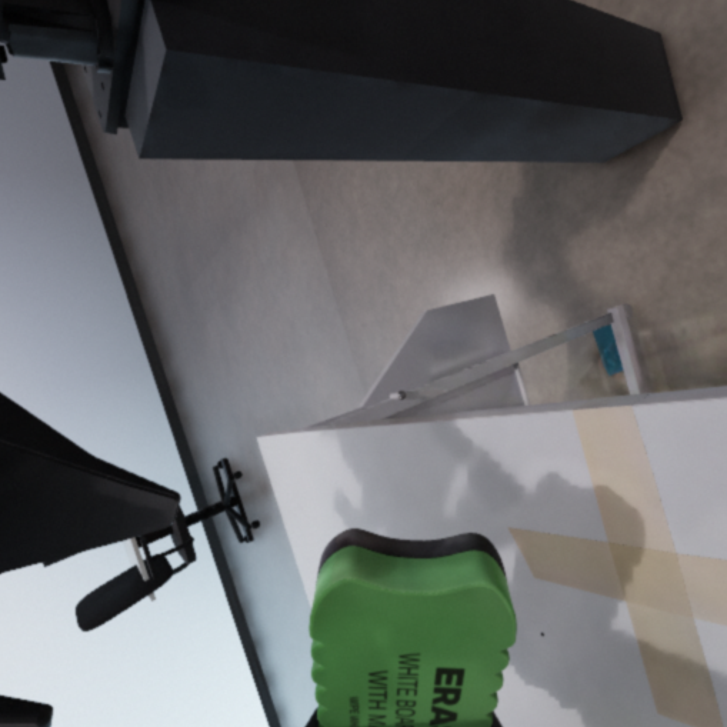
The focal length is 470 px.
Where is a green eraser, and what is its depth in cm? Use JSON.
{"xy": [407, 644], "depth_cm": 12.7}
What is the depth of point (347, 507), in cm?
36.5
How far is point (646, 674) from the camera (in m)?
0.190
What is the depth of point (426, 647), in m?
0.127
